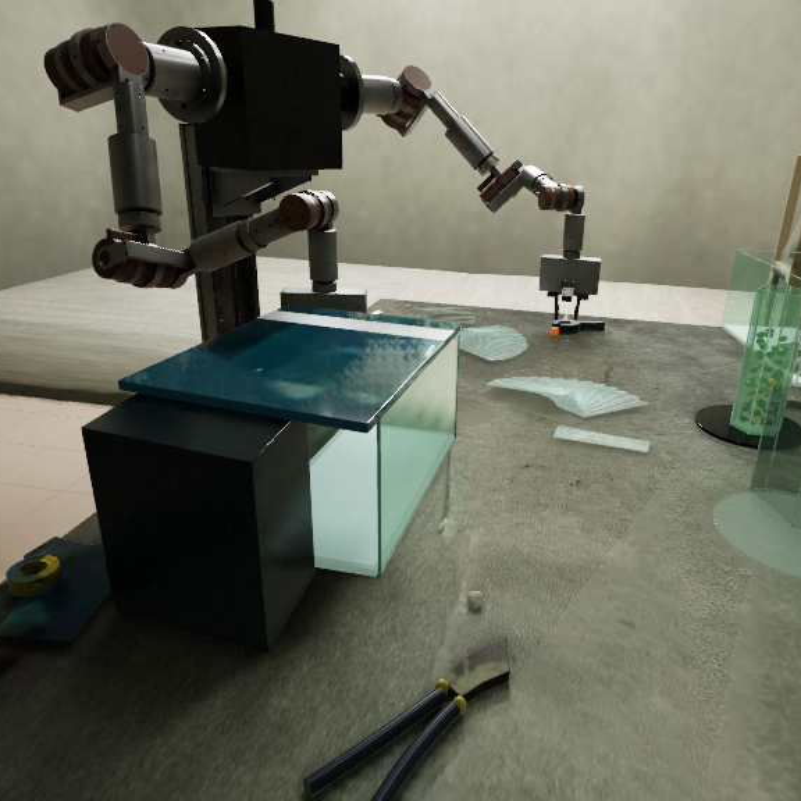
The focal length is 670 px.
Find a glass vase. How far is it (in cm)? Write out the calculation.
Pixel: (776, 312)
Edges: (752, 434), (785, 286)
Apparent size = √((785 - 752)² + (434 - 286)²) = 152 px
Real size ≈ 24.1 cm
Distance from the camera = focal length × real size / apparent size = 670 × 24.1 / 152 = 106.2 cm
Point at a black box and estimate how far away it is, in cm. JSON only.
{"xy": [224, 473], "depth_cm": 53.4}
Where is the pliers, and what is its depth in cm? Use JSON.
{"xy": [491, 665], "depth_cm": 57.7}
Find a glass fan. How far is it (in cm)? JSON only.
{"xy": [505, 344], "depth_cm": 147.7}
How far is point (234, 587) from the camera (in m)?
0.575
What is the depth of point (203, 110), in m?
1.350
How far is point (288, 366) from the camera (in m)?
0.705
